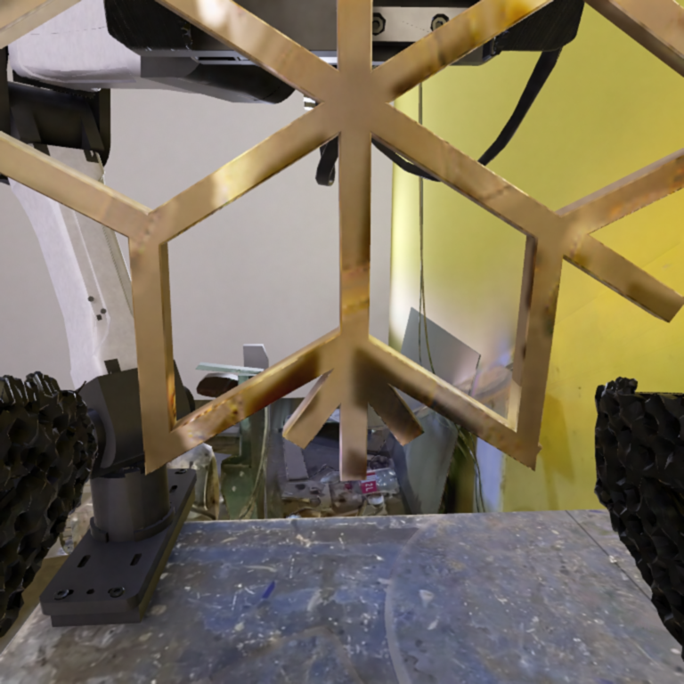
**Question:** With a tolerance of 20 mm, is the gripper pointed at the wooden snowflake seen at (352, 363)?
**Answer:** Yes

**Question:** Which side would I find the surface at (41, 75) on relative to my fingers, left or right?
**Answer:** That's left.

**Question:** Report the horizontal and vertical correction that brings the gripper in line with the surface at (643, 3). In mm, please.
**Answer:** Move 49 mm to the right and 70 mm up.

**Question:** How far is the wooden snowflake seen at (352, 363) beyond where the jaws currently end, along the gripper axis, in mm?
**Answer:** 9 mm more.

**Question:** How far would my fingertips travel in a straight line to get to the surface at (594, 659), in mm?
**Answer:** I'd put it at 360 mm.

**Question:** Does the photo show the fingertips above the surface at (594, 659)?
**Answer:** Yes.

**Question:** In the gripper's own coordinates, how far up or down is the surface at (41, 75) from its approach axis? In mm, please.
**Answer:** The up/down offset of the surface at (41, 75) from the tool axis, in the end effector's frame, is 123 mm up.

